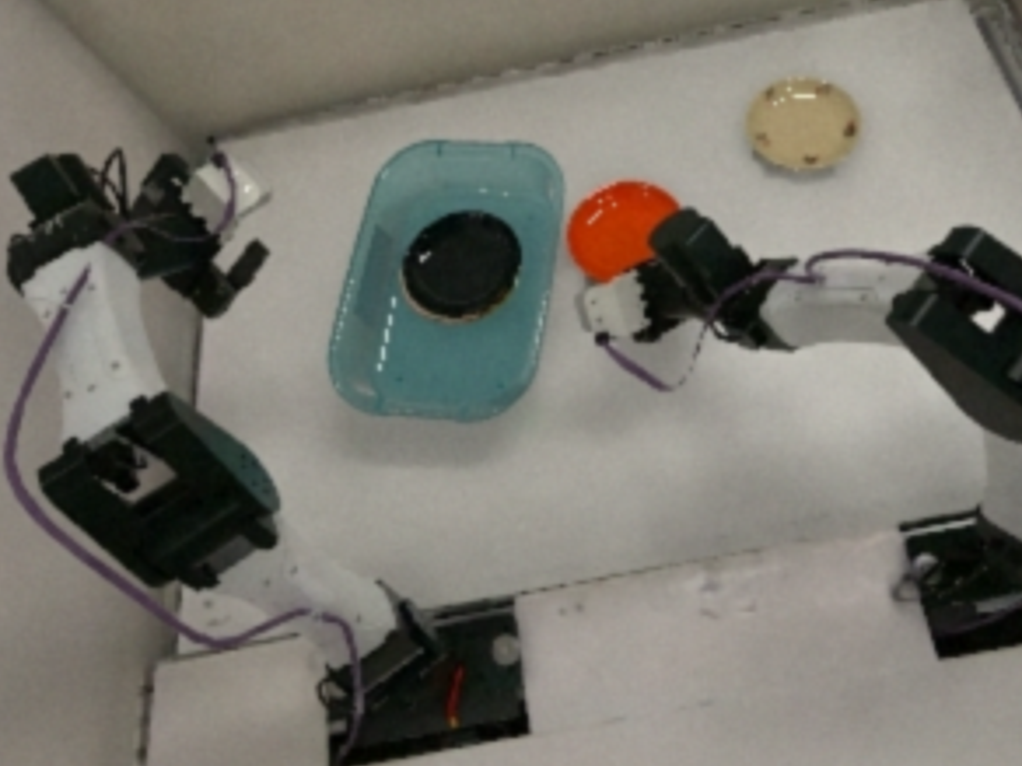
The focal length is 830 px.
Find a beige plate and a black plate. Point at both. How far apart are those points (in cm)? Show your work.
Beige plate: at (775, 124), depth ≈ 111.2 cm
Black plate: at (481, 260), depth ≈ 104.0 cm
Gap in the image plane ≈ 42.5 cm
Depth gap = 111.2 - 104.0 = 7.2 cm
Total distance = sqrt(gap in the image plane^2 + depth gap^2) = sqrt(42.5^2 + 7.2^2) = 43.1 cm
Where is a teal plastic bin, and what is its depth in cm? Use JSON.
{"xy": [404, 197], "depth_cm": 109.0}
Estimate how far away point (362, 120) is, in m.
1.205
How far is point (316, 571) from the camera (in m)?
0.653
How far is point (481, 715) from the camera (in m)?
0.834
